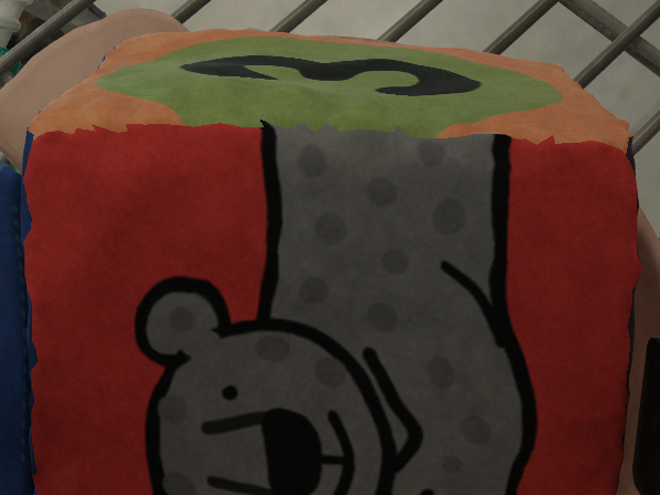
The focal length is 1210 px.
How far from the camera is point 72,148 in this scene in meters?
0.143

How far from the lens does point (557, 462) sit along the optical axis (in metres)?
0.154

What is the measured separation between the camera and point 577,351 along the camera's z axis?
0.150 m

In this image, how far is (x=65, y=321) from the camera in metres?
0.150

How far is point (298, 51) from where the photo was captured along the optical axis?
0.193 m

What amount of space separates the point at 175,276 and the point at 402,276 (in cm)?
2.8

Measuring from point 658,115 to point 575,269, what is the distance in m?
0.152

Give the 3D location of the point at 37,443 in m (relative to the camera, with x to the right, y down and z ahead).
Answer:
(-0.038, 0.026, 0.156)

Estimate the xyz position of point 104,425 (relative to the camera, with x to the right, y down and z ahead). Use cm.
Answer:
(-2.9, 2.3, 15.4)

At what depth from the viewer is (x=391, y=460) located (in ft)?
0.504

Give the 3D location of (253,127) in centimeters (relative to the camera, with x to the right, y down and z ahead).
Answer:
(-0.9, -1.4, 14.3)

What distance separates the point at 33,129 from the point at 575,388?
2.90 inches

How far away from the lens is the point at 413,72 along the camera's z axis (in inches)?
7.02

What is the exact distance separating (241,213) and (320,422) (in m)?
0.029

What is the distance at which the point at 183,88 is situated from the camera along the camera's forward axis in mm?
150

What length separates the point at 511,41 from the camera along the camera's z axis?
296mm
